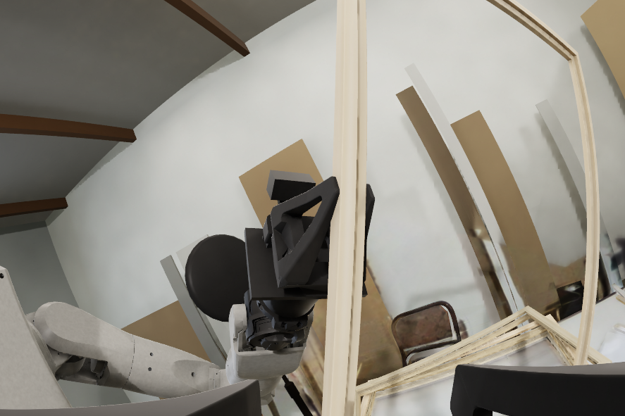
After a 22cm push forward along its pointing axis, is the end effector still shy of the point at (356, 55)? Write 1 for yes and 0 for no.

0

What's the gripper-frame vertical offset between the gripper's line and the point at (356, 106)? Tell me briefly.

Looks like 12.0cm up.

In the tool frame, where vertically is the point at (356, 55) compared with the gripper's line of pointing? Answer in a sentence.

That's 16.0cm up, gripper frame.

